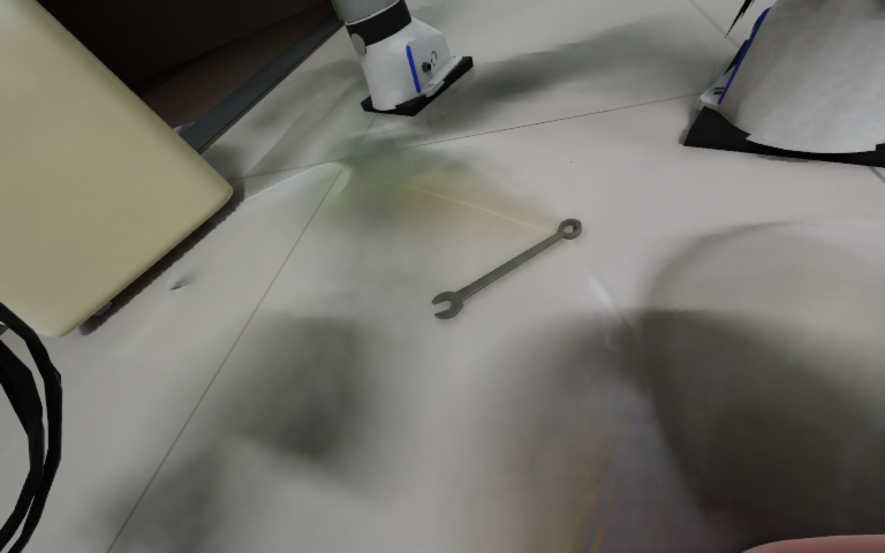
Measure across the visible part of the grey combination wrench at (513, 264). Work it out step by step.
True size ≈ 14.7 cm
Endpoints: (451, 302), (581, 225)
Size in the image = √((581 − 451)² + (302 − 225)²) = 151 px
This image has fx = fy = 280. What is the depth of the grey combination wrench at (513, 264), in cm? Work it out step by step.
Distance from the camera = focal length × true size / size in the image = 280 × 14.7 / 151 = 27.3 cm
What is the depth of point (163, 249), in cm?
45.8
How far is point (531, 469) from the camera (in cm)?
18.4
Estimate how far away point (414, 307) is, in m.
0.286
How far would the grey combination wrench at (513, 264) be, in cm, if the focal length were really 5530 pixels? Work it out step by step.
Distance from the camera = focal length × true size / size in the image = 5530 × 14.7 / 151 = 538.4 cm
